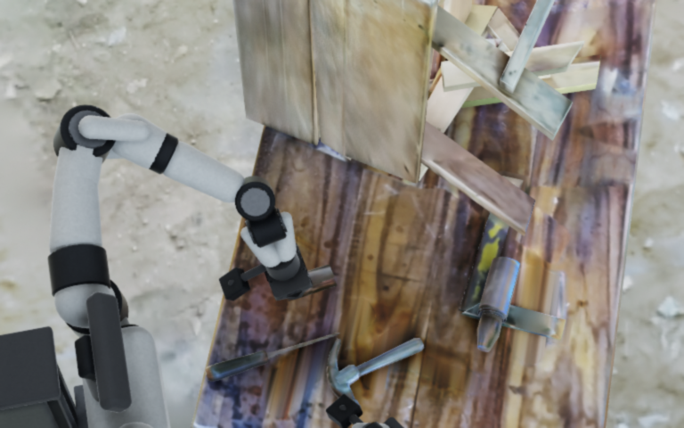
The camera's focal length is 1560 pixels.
> the depth at the spot at (631, 12)? In meters, please. Tell me briefly.
Estimated at 3.07 m.
> Which has the larger depth value, the brown cylinder at (506, 271) or the spot at (135, 176)? Answer in a sentence.
That's the spot at (135, 176).
> In three-dimensional space, how far apart are the dark handled chisel at (217, 372) and the spot at (278, 305)? In meters, please. Answer in a sentence.
That's roughly 0.17 m.
> Identify whichever of the spot at (19, 262) and the spot at (278, 305) lies farther from the camera. Answer in a sentence.
The spot at (19, 262) is deeper.
> What's the distance from my viewpoint to the dark handled chisel at (217, 372)? In meters, please. Tell me briefly.
Maybe 2.69 m.
> From the spot at (92, 204), how far is the brown cylinder at (506, 271)? In meters, please. Tell me briefly.
Around 0.78 m, point to point.
> What's the depth to the spot at (92, 204)? In meters, please. Tell me briefly.
Around 2.35 m.
> How far off is the spot at (613, 203) from the spot at (342, 289)? In meters, please. Tell me briefly.
Roughly 0.53 m.
